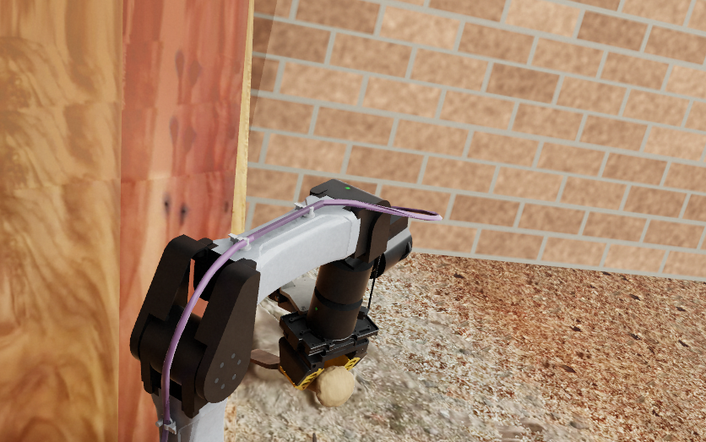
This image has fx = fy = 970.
Question: Camera distance of the spot at pixel (323,130), in m?
Answer: 2.7 metres.

Question: What depth does the camera see the wooden handled chisel at (339,381) at, in m?
Answer: 1.1 metres.

Question: Find the distance between the wooden handled chisel at (339,381) and the spot at pixel (323,130). [m]
Answer: 1.6 metres.

Question: How far from the camera would you say the spot at pixel (536,43) is, in m?
Answer: 2.8 metres.

Question: which one closer to camera, the spot at pixel (437,389) or the spot at pixel (372,111)?
Answer: The spot at pixel (437,389).

